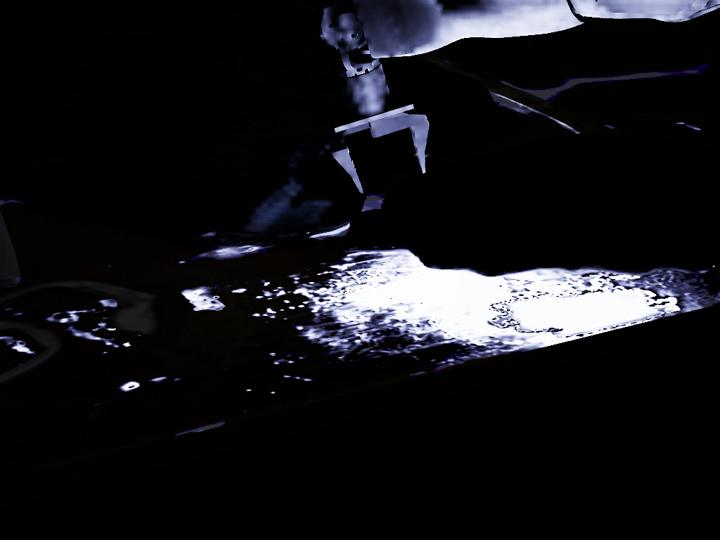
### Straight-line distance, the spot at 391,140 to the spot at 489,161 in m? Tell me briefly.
Looks like 0.15m.

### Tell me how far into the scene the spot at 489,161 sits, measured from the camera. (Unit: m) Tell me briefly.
Looks like 2.28m.

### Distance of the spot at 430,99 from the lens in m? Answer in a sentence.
I'd say 2.44m.

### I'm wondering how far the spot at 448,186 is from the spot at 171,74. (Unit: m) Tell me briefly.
~0.52m

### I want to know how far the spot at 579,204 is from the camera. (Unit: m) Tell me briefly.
2.07m from the camera.

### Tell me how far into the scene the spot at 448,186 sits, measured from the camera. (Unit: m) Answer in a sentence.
I'd estimate 2.18m.

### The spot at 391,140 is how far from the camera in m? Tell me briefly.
Roughly 2.34m.

